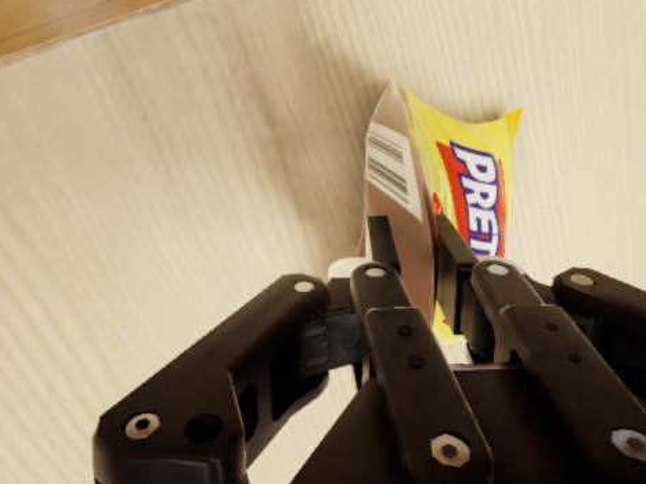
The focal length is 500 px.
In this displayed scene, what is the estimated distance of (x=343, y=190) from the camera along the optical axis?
20.4cm

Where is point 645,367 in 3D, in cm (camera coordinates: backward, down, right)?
(-12.1, 2.6, 7.3)

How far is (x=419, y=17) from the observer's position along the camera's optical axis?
19.0 cm

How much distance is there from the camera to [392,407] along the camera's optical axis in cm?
8.4

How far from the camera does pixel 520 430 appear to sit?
0.09 meters

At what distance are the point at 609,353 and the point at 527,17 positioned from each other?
0.522 feet

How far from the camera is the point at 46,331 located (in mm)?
170

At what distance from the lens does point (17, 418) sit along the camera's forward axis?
6.97 inches

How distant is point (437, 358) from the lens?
9.1 cm

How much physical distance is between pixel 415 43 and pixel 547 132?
99 mm

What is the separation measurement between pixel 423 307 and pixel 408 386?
0.286ft

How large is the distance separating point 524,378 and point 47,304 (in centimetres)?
14.2

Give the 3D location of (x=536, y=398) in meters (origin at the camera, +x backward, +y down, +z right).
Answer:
(-0.093, 0.025, 0.037)

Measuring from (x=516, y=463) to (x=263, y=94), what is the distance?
0.440 ft

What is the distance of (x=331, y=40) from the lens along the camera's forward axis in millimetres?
176

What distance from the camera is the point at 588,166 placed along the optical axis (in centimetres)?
27.7

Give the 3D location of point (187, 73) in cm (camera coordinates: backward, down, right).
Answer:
(-15.7, -5.6, -4.4)
